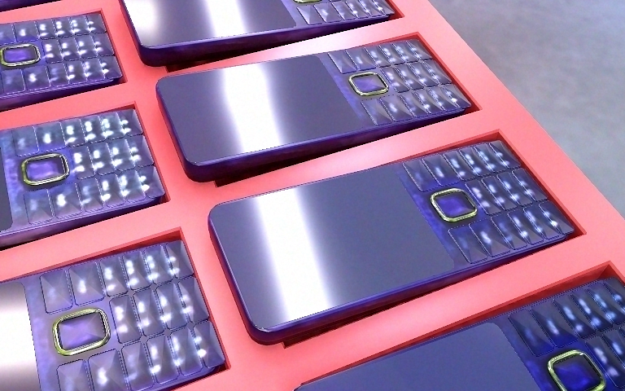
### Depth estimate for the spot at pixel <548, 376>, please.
Maybe 19.0 centimeters.

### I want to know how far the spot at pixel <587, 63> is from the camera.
It's 143.9 centimeters away.

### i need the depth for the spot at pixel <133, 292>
Depth: 20.6 centimeters.

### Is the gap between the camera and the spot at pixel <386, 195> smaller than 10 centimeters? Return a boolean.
false

